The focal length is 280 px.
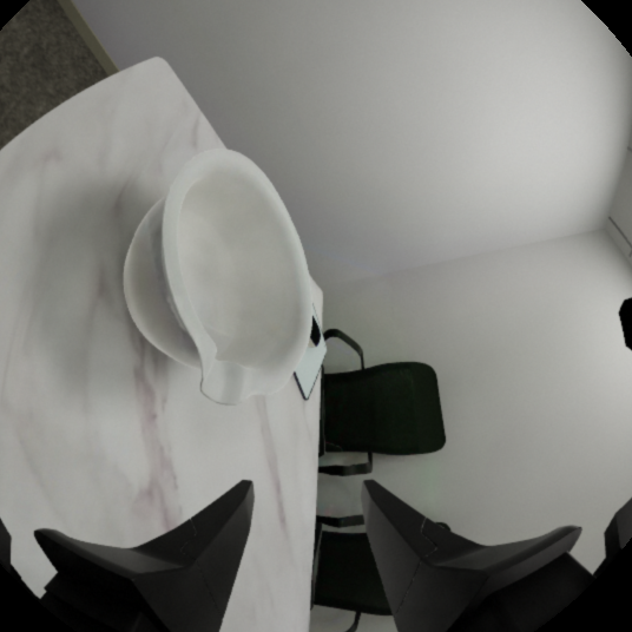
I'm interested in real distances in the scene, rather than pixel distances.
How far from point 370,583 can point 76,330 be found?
1.347m

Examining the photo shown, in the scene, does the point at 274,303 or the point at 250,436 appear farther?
the point at 250,436

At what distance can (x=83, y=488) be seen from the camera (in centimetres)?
13.8

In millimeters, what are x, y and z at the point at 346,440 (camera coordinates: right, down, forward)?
(142, 580, 1211)

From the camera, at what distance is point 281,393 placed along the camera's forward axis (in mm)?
491

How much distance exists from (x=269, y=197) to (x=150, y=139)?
187mm

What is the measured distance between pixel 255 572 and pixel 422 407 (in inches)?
44.37

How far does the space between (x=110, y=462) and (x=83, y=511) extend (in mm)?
54

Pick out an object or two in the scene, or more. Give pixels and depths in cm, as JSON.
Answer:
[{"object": "white bowl", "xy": [222, 264], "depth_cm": 32.0}]

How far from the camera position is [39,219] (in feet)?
0.446

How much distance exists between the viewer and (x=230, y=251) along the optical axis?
0.315 meters

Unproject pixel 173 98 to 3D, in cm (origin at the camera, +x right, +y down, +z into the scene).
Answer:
(-21.6, -33.0, 29.4)

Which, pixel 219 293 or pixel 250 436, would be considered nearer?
pixel 219 293

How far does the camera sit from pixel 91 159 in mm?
181

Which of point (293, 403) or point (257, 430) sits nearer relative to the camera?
point (257, 430)

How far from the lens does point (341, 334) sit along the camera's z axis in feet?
3.964

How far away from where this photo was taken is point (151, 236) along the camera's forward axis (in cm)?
15.9

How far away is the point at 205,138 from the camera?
1.220 ft
